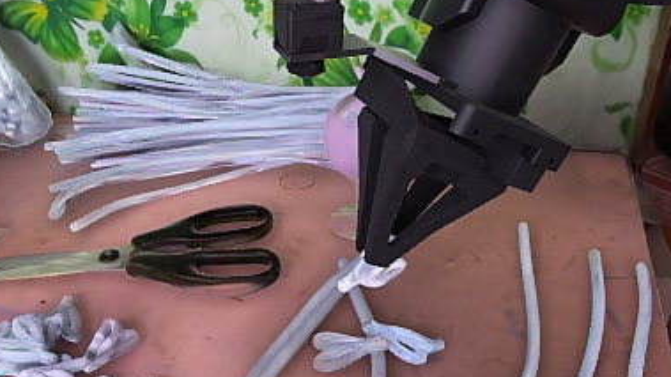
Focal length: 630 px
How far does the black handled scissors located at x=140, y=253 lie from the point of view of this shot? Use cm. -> Its depth is about 42.0 centimeters.
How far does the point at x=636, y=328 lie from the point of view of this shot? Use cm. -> Its depth is about 36.6 centimeters.
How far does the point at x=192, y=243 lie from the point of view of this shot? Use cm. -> Its depth is about 44.0 centimeters.
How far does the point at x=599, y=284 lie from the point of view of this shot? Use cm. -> Its depth is about 39.8 centimeters.
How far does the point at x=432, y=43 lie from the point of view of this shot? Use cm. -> Its depth is about 30.9 centimeters.
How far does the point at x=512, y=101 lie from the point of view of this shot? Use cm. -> Its depth is about 30.4 centimeters.
